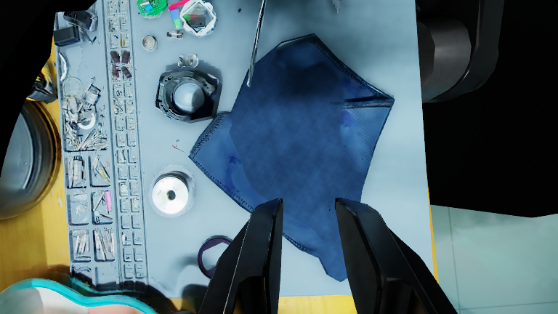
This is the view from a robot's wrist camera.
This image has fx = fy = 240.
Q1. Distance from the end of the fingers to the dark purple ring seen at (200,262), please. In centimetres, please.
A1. It measures 12.9 centimetres.

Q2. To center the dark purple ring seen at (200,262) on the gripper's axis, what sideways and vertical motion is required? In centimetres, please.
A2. It's 7.9 centimetres left and 8.9 centimetres down.

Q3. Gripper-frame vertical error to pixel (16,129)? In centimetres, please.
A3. You'd move 1.2 centimetres up.

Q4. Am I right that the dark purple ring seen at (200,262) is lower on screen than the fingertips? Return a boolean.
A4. True.

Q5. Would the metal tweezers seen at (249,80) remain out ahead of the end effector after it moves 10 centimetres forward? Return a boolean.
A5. False

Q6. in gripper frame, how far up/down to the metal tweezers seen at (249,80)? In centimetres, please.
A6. It's 4.9 centimetres up in the gripper's frame.

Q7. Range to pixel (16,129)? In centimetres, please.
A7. About 17.6 centimetres from the camera.

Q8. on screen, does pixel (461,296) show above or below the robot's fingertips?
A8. In the photo, pixel (461,296) is below the robot's fingertips.

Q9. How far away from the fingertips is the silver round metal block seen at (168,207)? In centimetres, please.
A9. About 12.6 centimetres straight-line.

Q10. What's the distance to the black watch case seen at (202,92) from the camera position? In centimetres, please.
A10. Close to 18.6 centimetres.

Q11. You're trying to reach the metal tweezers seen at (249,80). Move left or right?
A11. Pretty sure it's left.

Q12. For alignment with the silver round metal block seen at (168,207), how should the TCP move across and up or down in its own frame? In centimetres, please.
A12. You'd move 10.2 centimetres left and 4.5 centimetres down.

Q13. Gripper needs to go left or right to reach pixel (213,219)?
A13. It's left for pixel (213,219).

